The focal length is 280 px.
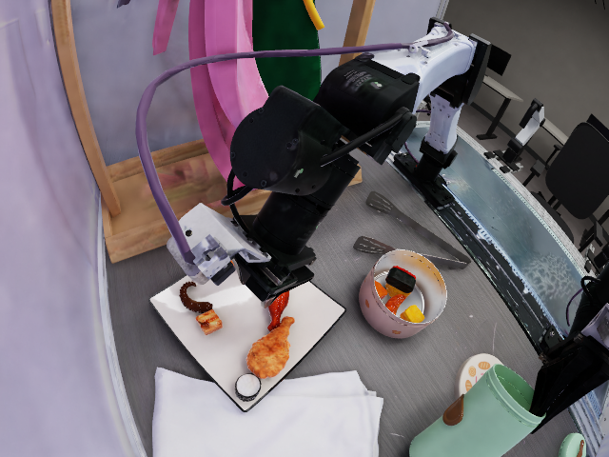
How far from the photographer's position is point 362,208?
59.2 centimetres

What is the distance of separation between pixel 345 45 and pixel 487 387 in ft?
2.062

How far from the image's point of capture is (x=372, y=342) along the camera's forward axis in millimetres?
403

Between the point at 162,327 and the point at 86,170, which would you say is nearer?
the point at 162,327

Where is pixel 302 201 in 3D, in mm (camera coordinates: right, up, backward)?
(-2, 23, -236)

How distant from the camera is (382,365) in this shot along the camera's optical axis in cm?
38.0

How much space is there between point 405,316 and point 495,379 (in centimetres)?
19.7

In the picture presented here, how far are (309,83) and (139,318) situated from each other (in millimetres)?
446

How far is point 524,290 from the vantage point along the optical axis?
1.685 ft

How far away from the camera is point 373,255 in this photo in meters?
0.514

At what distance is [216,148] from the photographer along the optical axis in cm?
33.6

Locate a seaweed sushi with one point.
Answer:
(392, 279)

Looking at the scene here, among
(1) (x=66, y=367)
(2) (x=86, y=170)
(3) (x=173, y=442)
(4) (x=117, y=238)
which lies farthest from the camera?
(2) (x=86, y=170)

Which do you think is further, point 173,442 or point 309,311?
point 309,311

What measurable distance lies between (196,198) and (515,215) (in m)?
0.917

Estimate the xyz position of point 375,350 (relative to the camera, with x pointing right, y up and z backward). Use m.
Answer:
(0.111, -0.192, -0.394)

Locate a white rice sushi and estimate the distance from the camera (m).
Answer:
(245, 387), 0.298 m

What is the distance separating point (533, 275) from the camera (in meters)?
0.557

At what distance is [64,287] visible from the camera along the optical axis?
0.897 ft

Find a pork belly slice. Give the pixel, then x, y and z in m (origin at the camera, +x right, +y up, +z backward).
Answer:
(209,317), at (-0.135, -0.127, -0.363)
